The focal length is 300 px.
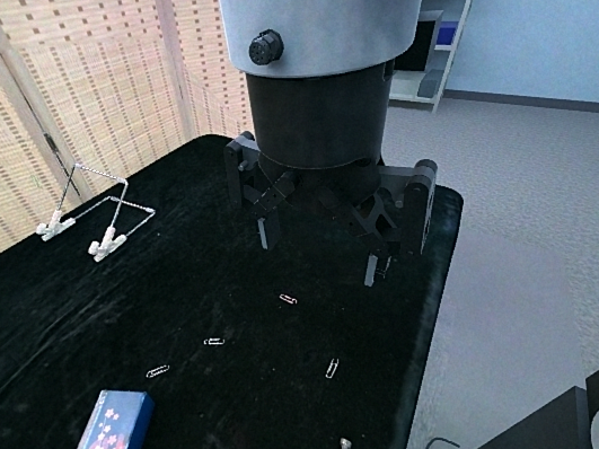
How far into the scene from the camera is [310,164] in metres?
0.158

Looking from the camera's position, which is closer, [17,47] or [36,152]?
[17,47]

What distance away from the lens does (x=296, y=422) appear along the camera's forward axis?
0.328 m

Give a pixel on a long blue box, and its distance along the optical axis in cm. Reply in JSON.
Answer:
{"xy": [108, 431], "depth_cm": 27.5}

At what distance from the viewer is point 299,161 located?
15.8cm

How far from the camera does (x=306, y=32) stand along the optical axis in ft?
0.370

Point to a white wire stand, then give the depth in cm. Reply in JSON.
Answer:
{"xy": [108, 248], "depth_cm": 50.7}

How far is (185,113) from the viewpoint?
1.096 meters

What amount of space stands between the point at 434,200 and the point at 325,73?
1.950 ft

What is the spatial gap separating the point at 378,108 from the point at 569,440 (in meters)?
0.428

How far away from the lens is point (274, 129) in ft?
0.497

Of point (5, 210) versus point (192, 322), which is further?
point (5, 210)

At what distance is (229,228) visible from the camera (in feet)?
1.886

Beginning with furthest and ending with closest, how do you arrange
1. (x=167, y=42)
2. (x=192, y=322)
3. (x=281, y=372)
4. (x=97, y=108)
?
1. (x=167, y=42)
2. (x=97, y=108)
3. (x=192, y=322)
4. (x=281, y=372)

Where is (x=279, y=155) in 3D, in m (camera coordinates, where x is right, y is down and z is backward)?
(-0.013, -0.037, -0.161)

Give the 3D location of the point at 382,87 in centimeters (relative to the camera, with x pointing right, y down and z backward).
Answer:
(3.6, -6.3, -14.7)

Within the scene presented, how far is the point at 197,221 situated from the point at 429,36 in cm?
50.6

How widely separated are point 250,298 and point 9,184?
0.676 meters

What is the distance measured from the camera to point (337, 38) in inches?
4.52
